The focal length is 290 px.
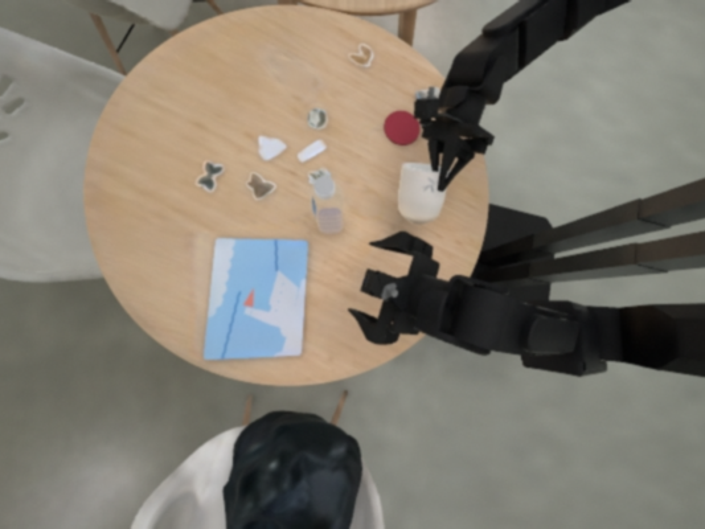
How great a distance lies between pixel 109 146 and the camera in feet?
2.20

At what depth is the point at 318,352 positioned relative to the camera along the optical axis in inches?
24.72

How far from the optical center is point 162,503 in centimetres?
76.1

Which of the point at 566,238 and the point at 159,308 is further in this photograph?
the point at 566,238

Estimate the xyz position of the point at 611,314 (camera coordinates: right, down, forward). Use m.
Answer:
(0.419, 0.079, 0.428)

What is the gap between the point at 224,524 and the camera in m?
0.86

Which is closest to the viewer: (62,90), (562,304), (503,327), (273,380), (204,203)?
(503,327)

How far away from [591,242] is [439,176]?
547 millimetres

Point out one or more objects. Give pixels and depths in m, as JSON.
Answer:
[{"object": "dark green sticker", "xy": [210, 169], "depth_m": 0.669}, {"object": "clear plastic bottle", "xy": [328, 213], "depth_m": 0.499}, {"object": "white mug", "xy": [418, 179], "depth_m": 0.470}, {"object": "red round coaster", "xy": [401, 131], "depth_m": 0.691}]

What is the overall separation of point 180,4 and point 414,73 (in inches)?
37.94

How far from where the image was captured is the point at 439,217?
672 millimetres

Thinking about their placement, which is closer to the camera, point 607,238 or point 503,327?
point 503,327

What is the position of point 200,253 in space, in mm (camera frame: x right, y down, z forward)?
(-326, -25, 648)

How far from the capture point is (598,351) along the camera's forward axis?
16.10 inches

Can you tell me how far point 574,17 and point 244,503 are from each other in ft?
3.86

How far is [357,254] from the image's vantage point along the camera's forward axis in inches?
25.84

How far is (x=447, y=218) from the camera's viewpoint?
673 mm

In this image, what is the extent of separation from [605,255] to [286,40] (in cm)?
90.5
